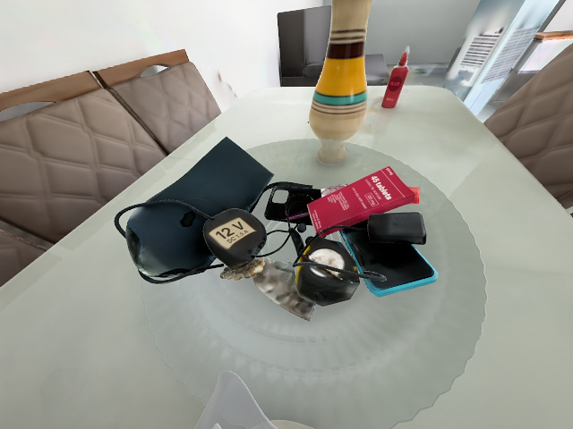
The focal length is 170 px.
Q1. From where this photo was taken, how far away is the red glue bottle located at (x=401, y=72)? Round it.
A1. 55cm

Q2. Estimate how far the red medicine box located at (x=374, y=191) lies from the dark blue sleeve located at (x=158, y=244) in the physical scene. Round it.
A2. 29cm

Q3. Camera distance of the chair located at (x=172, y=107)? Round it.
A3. 73cm

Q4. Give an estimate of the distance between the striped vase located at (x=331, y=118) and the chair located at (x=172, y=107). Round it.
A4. 75cm

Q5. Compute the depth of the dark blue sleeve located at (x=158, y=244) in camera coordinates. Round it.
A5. 20cm

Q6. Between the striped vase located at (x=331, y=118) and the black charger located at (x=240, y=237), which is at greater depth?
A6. The striped vase

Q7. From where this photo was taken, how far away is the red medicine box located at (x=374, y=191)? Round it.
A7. 25cm

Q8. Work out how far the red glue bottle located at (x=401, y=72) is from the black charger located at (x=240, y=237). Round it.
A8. 72cm

